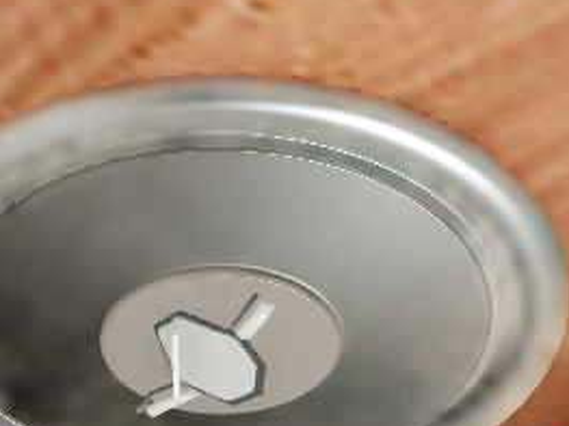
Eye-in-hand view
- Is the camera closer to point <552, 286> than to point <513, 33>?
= no
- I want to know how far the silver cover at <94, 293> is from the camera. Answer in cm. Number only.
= 21.3
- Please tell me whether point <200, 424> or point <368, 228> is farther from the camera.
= point <200, 424>
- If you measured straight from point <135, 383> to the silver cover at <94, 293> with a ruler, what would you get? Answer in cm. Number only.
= 2.1
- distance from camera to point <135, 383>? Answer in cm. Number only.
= 22.8
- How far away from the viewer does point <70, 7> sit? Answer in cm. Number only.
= 17.8
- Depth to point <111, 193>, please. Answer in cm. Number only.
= 19.9
